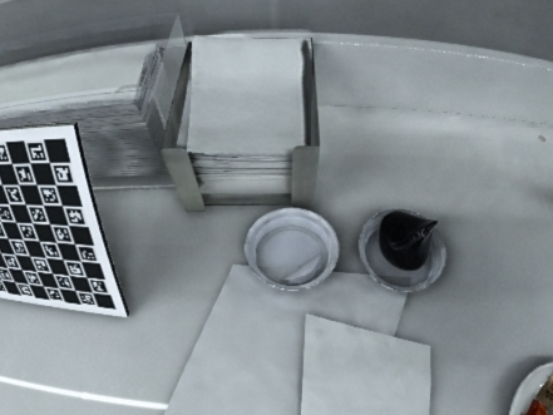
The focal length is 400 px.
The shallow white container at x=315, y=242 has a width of 0.094 m.
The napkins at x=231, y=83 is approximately 0.123 m in width.
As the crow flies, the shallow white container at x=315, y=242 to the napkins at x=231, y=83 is 0.188 m.
